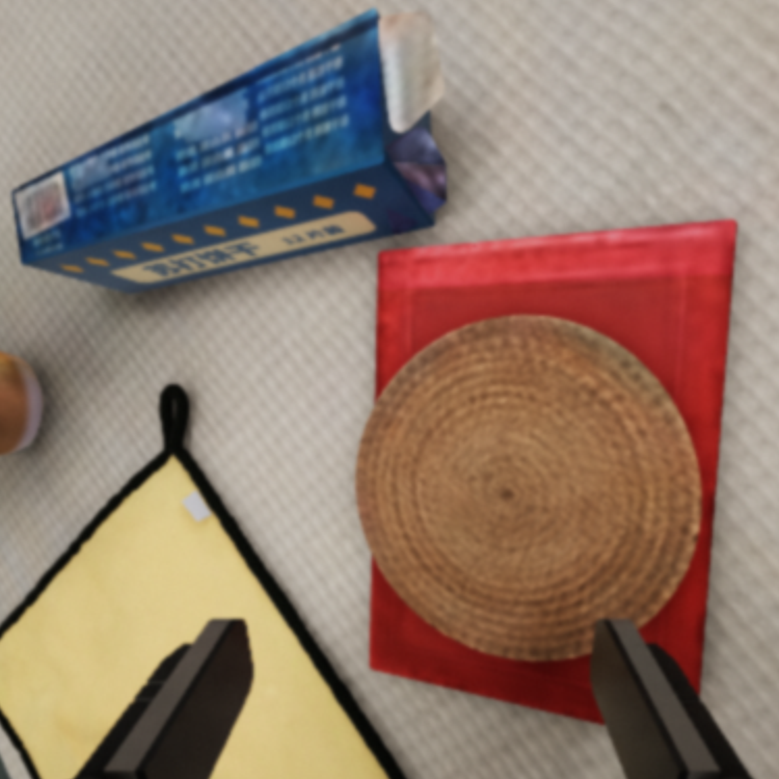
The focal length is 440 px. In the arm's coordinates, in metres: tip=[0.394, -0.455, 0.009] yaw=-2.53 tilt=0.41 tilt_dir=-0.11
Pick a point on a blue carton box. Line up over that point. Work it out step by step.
Blue carton box: pixel (287, 121)
Where the gripper would land: (492, 535)
Offset right in the picture: about -0.077 m
Offset up in the picture: about 0.175 m
Picture right, in the arm's axes = (cos(yaw), sin(yaw)) = (cos(-2.53), sin(-2.53)) = (-0.819, -0.574)
Picture up, in the arm's axes = (-sin(yaw), cos(yaw)) = (0.574, -0.819)
Move = offset right * picture right + offset up * picture up = -0.077 * (-0.819, -0.574) + 0.175 * (0.574, -0.819) = (0.164, -0.099) m
Goal = tip + move = (0.394, -0.455) + (0.164, -0.099) = (0.558, -0.554) m
Length of the move = sqrt(0.164^2 + (-0.099)^2) = 0.192 m
Lined up already (within 0.02 m)? 0.192 >= 0.02, so no
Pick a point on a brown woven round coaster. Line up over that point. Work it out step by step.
Brown woven round coaster: pixel (520, 416)
Where the gripper would land: (492, 535)
Offset right in the picture: about 0.012 m
Offset up in the picture: about 0.055 m
Picture right, in the arm's axes = (cos(yaw), sin(yaw)) = (cos(-2.53), sin(-2.53)) = (-0.819, -0.574)
Picture up, in the arm's axes = (-sin(yaw), cos(yaw)) = (0.574, -0.819)
Move = offset right * picture right + offset up * picture up = 0.012 * (-0.819, -0.574) + 0.055 * (0.574, -0.819) = (0.022, -0.052) m
Goal = tip + move = (0.394, -0.455) + (0.022, -0.052) = (0.416, -0.507) m
Length of the move = sqrt(0.022^2 + (-0.052)^2) = 0.056 m
Lined up already (within 0.02 m)? 0.056 >= 0.02, so no
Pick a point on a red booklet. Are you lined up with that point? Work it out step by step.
Red booklet: pixel (655, 302)
Where the gripper would land: (492, 535)
Offset right in the picture: about 0.067 m
Offset up in the picture: about 0.102 m
Picture right, in the arm's axes = (cos(yaw), sin(yaw)) = (cos(-2.53), sin(-2.53)) = (-0.819, -0.574)
Picture up, in the arm's axes = (-sin(yaw), cos(yaw)) = (0.574, -0.819)
Move = offset right * picture right + offset up * picture up = 0.067 * (-0.819, -0.574) + 0.102 * (0.574, -0.819) = (0.004, -0.122) m
Goal = tip + move = (0.394, -0.455) + (0.004, -0.122) = (0.398, -0.577) m
Length of the move = sqrt(0.004^2 + (-0.122)^2) = 0.122 m
Lined up (within 0.02 m)? 0.122 >= 0.02, so no
